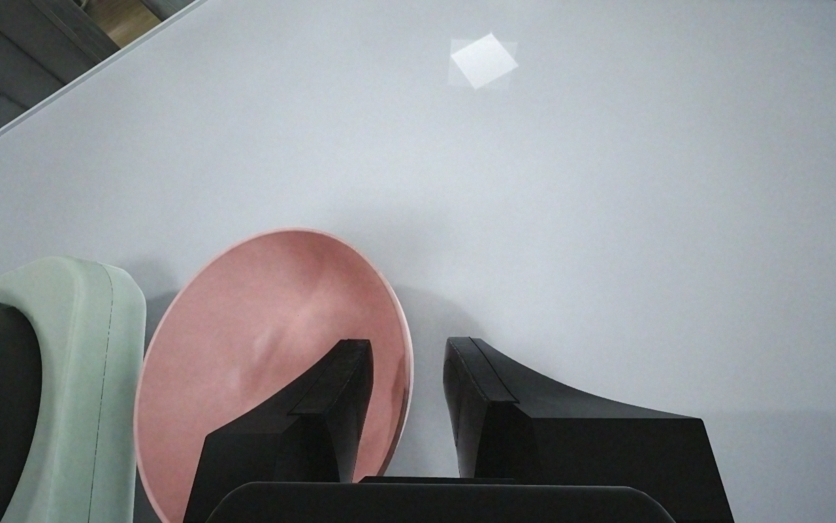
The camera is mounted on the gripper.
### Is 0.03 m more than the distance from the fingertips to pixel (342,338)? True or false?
false

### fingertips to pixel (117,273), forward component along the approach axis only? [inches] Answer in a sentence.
Counting only the direction the gripper points, pixel (117,273) is ahead of the jaw tips by 2.6 in.

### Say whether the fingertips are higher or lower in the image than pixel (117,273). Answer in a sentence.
In the image, the fingertips appear lower than pixel (117,273).

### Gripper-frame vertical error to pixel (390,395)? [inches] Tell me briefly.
Shift 1.1 in down.

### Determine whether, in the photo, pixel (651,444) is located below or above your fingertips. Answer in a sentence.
Pixel (651,444) appears below the fingertips in the photo.

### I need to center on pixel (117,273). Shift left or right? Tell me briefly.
To center on pixel (117,273), the arm must translate left.

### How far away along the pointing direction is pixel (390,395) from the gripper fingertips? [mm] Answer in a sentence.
For the fingertips to be even with pixel (390,395), the arm must advance 16 mm.

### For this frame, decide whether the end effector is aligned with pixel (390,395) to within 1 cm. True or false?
false

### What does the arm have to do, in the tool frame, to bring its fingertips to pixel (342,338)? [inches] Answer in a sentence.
It's 1.6 in left, 0.5 in down and 1.8 in forward in the gripper's frame.

